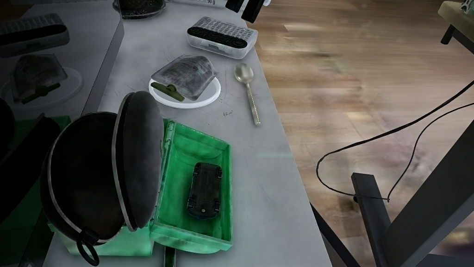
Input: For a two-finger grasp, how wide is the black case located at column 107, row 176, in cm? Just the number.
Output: 11.6
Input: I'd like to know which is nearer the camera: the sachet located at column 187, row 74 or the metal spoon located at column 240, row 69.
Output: sachet
